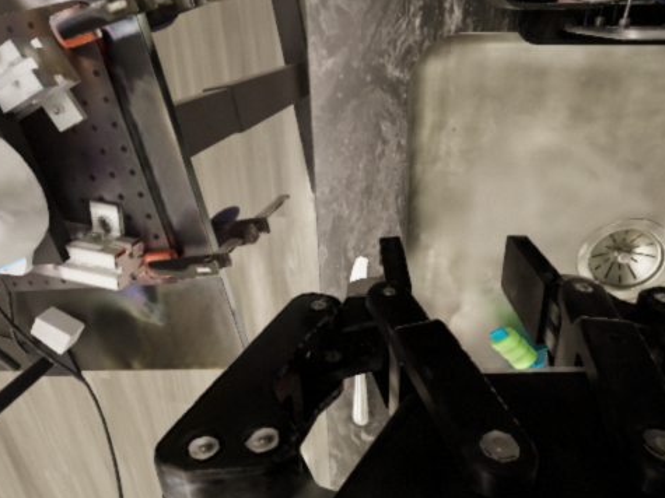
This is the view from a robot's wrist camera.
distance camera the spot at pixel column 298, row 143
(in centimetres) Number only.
134.9
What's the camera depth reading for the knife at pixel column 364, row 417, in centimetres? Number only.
55.9
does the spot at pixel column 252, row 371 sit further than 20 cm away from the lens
No
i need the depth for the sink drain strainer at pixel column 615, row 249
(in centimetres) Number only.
58.2
